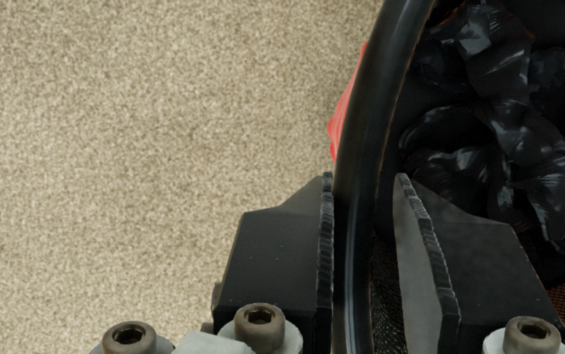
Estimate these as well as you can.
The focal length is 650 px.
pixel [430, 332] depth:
82 millimetres
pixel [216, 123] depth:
398 millimetres
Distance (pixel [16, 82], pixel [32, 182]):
61 millimetres
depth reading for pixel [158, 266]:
410 millimetres
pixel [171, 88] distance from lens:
394 millimetres
